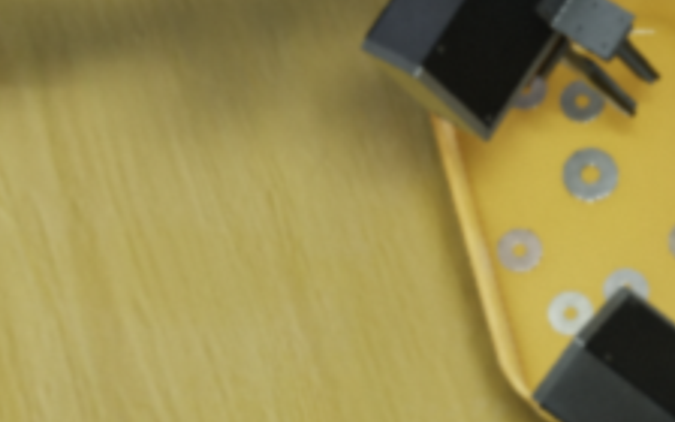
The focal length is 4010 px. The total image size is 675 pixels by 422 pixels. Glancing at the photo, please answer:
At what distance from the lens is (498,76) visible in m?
2.036

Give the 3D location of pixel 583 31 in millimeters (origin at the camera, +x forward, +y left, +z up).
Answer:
(2041, -125, 91)

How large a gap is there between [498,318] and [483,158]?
0.385ft

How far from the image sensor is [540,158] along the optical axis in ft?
7.169

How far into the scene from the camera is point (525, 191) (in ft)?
7.151

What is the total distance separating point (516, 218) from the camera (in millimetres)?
2175

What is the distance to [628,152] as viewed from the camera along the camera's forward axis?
7.162ft

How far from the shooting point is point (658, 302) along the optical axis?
215.5 cm

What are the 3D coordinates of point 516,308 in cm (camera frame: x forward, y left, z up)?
(215.9, -9.7, -5.3)

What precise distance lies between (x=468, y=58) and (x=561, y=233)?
18.8 centimetres

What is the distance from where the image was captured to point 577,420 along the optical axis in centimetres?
195.6

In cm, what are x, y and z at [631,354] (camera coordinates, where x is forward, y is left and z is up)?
(195.7, -14.3, -7.0)

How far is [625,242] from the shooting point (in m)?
2.167

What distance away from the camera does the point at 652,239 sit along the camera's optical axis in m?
2.166
